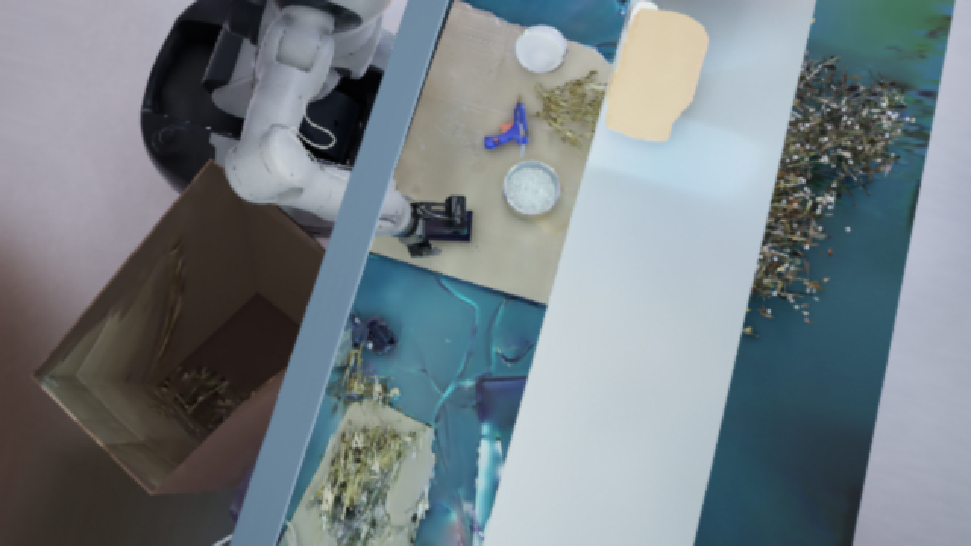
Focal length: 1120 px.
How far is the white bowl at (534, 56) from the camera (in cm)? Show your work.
Real size: about 11.8 cm
Edges: (515, 50), (567, 50)
Size in the image = 567 - 515 = 52 px
Depth = focal length * real size / size in the image = 1120 * 11.8 / 52 = 254.2 cm
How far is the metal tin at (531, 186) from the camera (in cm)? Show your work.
Real size: about 12.9 cm
Edges: (531, 160), (531, 218)
Size in the image = 218 - 160 = 58 px
Depth = focal length * real size / size in the image = 1120 * 12.9 / 58 = 249.1 cm
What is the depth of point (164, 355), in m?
3.000
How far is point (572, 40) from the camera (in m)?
2.633
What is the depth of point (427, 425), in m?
2.399
